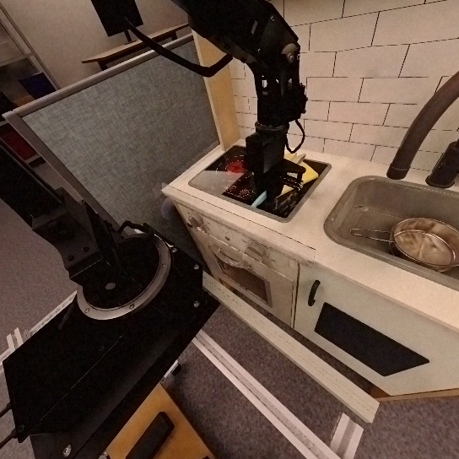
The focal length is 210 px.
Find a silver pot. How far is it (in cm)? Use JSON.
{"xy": [410, 239], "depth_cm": 36.5}
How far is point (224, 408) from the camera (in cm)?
72.7
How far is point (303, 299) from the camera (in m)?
0.457
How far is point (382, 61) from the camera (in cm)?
31.9
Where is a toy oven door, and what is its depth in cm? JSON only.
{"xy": [221, 261], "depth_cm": 65.2}
